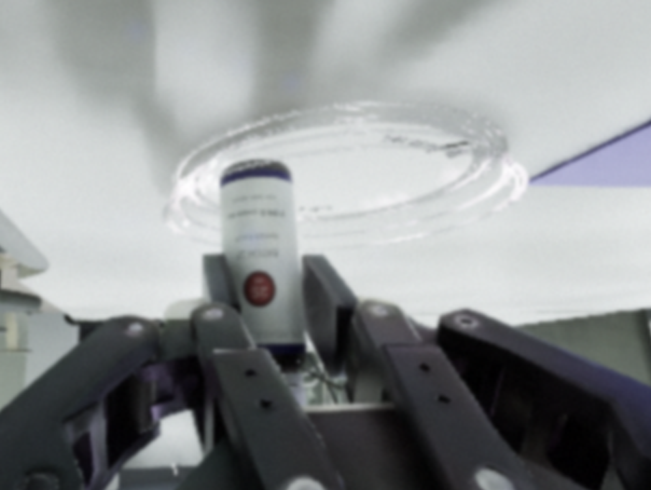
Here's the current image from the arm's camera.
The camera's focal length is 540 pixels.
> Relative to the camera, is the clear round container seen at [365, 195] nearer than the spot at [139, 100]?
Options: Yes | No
No
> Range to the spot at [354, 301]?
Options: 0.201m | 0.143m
0.143m
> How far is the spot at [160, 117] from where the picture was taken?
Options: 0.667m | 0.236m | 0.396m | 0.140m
0.140m
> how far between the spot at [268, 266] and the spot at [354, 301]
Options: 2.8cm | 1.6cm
2.8cm
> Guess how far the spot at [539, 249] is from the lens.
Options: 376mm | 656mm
376mm
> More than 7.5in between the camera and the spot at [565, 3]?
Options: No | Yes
No
